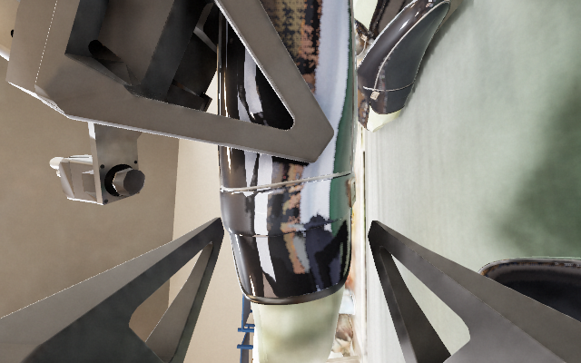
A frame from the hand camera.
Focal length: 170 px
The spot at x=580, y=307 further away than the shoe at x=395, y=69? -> nope
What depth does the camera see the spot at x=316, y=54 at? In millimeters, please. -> 73 mm
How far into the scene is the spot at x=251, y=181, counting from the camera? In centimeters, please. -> 6.8 cm
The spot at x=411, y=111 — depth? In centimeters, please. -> 31.7 cm
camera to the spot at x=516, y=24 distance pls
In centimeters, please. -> 16.6 cm
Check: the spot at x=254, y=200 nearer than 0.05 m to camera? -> nope
